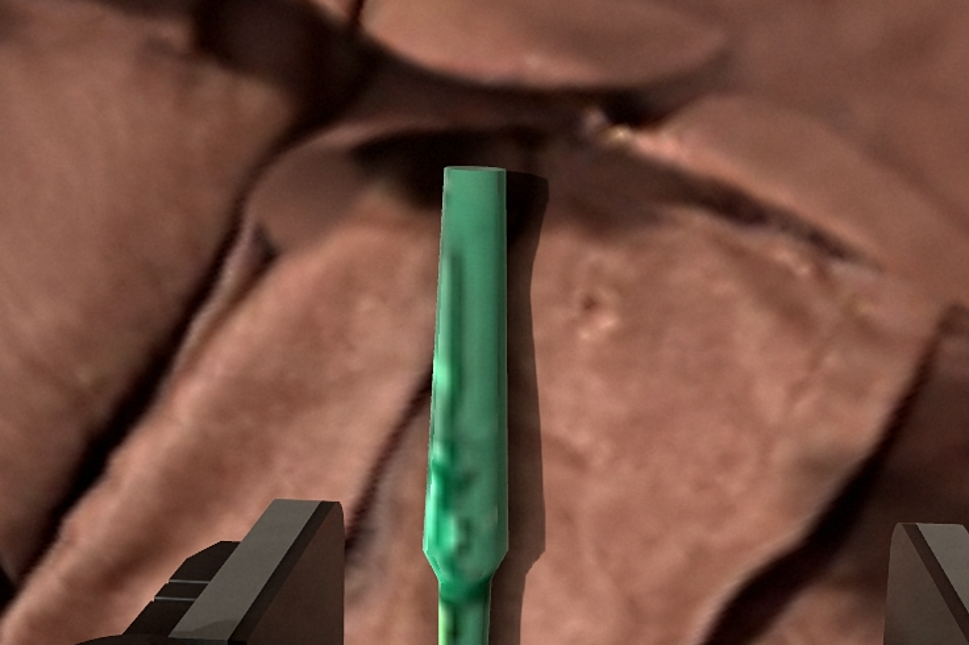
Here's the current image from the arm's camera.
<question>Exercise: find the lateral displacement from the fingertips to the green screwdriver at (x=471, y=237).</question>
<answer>Estimate: 1.0 inches to the left.</answer>
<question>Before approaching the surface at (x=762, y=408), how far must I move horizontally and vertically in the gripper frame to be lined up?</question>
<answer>To line the gripper up with the surface at (x=762, y=408) in its own frame, it should move 1.1 inches to the right and 0.4 inches down.</answer>
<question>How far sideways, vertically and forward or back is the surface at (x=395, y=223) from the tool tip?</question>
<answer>Approximately 1.6 inches to the left, 1.0 inches up and 4.3 inches forward.</answer>
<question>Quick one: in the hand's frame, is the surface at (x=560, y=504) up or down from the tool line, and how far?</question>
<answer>The gripper's vertical error to the surface at (x=560, y=504), expressed in its own frame, is 1.1 inches down.</answer>
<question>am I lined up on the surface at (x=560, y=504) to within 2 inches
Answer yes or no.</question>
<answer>Yes</answer>
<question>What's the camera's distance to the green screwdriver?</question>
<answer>Roughly 9.6 inches from the viewpoint.</answer>
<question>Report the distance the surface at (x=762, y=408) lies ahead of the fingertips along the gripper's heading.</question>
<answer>Close to 4.3 inches.</answer>
